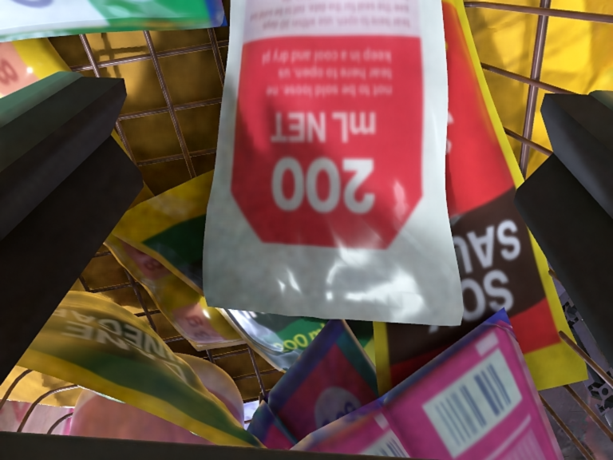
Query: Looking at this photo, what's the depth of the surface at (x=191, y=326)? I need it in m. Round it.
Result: 0.23
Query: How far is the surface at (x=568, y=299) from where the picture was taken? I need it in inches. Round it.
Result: 19
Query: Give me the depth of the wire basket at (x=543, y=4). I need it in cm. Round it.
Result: 14
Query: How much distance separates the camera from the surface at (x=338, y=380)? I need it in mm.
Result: 183
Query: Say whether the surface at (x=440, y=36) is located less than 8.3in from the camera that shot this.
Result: Yes.
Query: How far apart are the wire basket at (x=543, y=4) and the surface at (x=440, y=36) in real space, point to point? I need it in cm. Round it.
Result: 4
